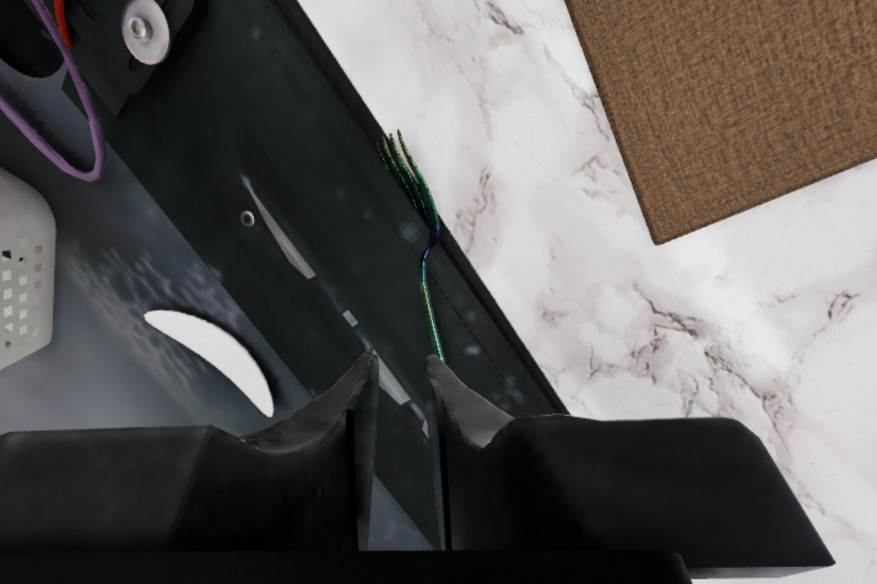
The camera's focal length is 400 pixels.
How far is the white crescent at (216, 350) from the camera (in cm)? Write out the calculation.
True span ~ 9.0 cm
Opposite edges: (166, 310), (270, 392)
Apparent span = sqrt((270 - 166)**2 + (392 - 310)**2) = 132 px
Distance from the camera = focal length * true span / apparent span = 400 * 9.0 / 132 = 27.3 cm
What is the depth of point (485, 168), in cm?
19.1
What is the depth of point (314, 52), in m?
0.20
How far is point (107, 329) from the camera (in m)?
0.31
